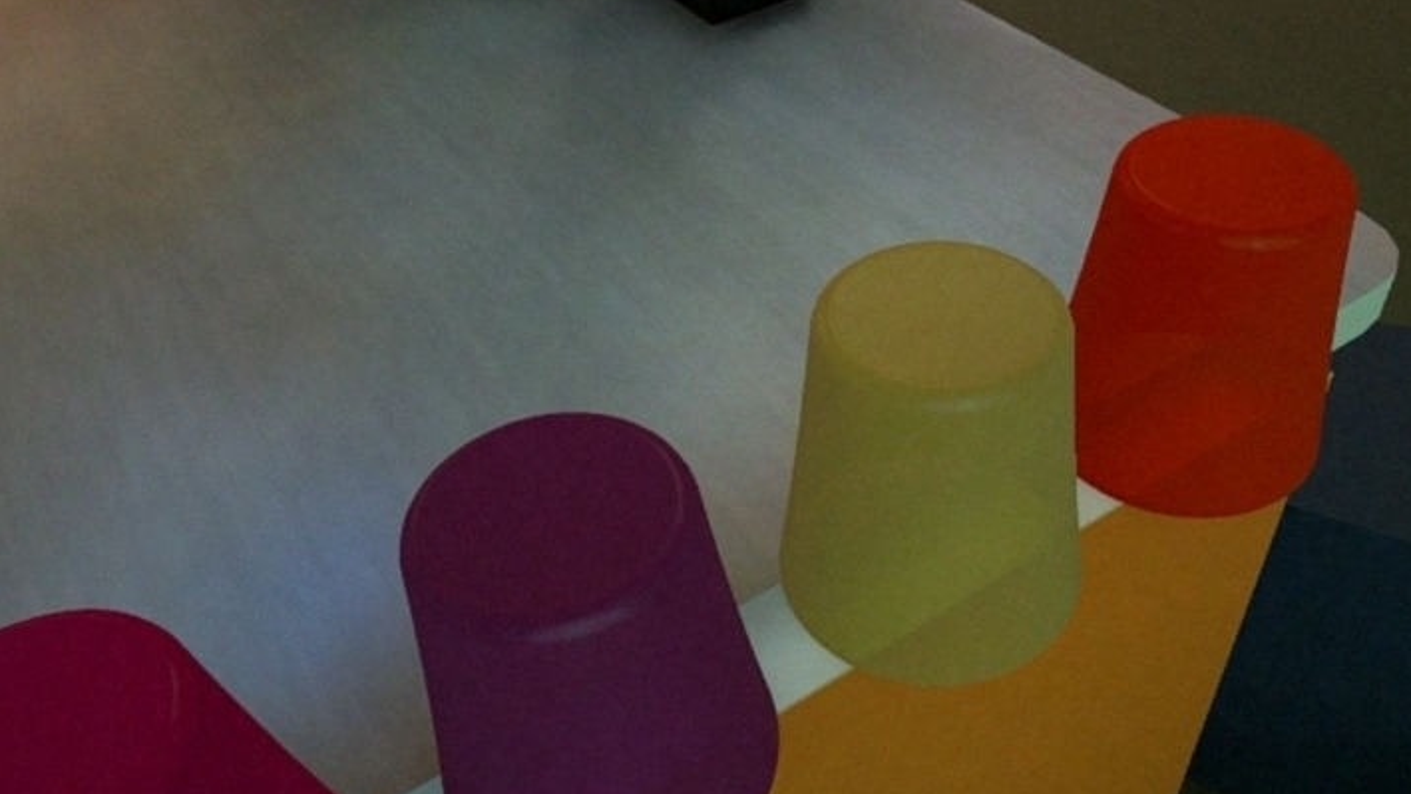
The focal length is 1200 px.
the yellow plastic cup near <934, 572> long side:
104 mm
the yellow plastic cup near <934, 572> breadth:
63 mm
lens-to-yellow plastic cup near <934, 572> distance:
264 mm
